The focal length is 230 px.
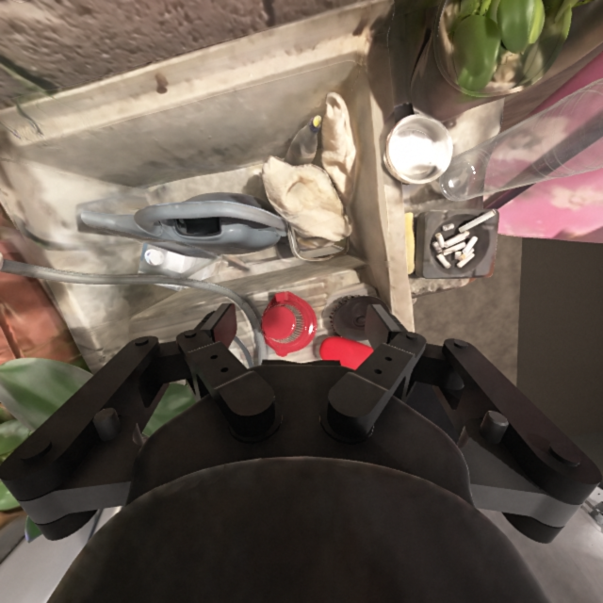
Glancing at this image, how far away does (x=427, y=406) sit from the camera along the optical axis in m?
0.53

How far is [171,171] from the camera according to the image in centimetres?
48.6

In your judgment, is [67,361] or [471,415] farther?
[67,361]

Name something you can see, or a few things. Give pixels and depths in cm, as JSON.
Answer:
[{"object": "large cream rag", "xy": [311, 212], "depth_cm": 39.5}, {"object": "white round tub", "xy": [420, 154], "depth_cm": 28.8}, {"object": "grey hose", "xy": [122, 279], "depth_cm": 33.3}, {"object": "clear plastic bottle", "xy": [501, 156], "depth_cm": 21.0}]

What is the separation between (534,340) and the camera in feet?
4.50

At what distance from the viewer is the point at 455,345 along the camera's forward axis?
97 millimetres

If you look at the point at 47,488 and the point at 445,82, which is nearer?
the point at 47,488

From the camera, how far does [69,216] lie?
36.5 centimetres

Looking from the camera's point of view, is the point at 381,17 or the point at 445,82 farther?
the point at 381,17

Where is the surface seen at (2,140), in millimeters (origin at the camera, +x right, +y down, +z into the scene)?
(-385, -207, 293)

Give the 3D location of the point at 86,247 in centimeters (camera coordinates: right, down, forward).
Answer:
(-36.2, -9.1, 38.3)

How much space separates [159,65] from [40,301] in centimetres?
35.6

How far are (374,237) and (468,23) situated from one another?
8.49 inches

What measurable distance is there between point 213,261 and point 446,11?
501 mm

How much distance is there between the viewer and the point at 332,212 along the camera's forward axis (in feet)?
1.32

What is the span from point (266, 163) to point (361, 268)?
0.24 metres

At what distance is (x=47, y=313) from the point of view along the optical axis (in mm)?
340

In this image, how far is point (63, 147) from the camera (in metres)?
0.31
